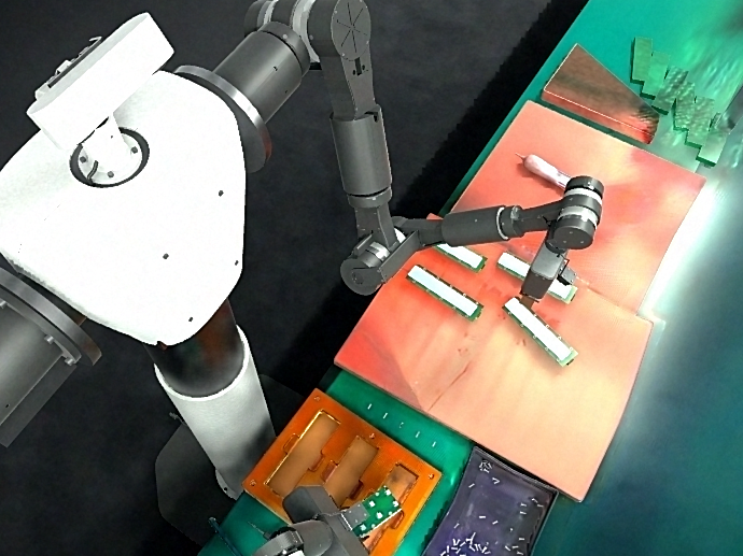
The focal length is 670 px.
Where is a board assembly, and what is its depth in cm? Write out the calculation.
Pixel: (560, 355)
Edge pixels: (509, 301), (571, 361)
Span in pixels = sqrt((571 - 509)^2 + (361 - 301)^2) = 86 px
Physical span: about 16.6 cm
Distance = focal length * physical span / span in pixels = 670 * 16.6 / 86 = 129.3 cm
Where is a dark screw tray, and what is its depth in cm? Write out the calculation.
Pixel: (478, 502)
Edge pixels: (445, 507), (534, 550)
Span in pixels = sqrt((534 - 445)^2 + (550 - 507)^2) = 99 px
Physical span: about 17.0 cm
Distance = focal length * physical span / span in pixels = 670 * 17.0 / 99 = 115.1 cm
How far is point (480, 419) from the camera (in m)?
1.265
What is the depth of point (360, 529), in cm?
107.3
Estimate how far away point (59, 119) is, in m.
0.591
